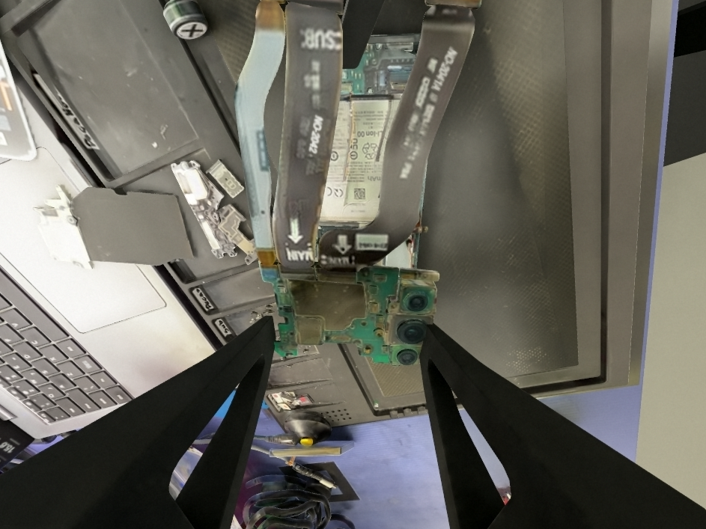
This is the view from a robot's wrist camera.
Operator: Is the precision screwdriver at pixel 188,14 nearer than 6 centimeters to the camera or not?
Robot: no
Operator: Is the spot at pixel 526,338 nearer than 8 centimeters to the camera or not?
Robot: no
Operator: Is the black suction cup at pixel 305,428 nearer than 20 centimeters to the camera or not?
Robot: no
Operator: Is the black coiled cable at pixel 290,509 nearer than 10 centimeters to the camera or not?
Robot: no
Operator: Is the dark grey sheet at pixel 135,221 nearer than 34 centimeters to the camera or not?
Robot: yes
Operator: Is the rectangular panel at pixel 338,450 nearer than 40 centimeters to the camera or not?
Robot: yes
